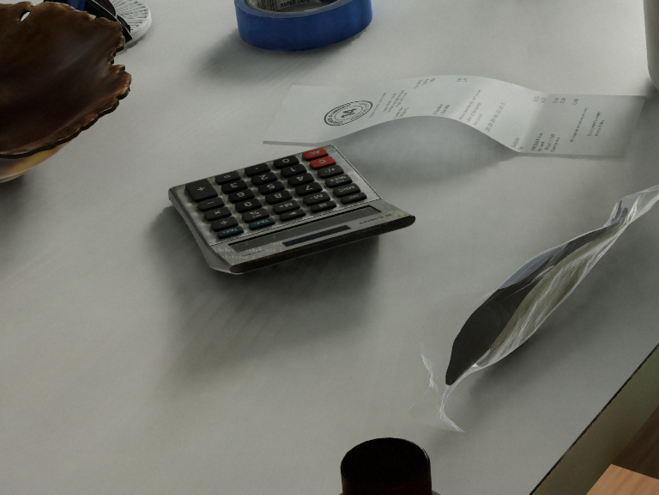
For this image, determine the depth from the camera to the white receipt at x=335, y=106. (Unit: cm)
108.9 cm

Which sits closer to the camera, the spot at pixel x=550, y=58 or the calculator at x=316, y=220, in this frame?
The calculator at x=316, y=220

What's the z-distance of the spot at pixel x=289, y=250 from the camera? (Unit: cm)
88.1 cm

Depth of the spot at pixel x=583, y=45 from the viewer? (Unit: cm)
112.6 cm

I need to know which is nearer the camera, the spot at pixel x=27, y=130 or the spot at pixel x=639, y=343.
The spot at pixel x=639, y=343

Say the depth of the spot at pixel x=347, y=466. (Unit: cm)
26.6 cm

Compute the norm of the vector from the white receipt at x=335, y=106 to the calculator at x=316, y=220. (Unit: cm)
17.7 cm

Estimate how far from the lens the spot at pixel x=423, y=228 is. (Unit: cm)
94.3 cm

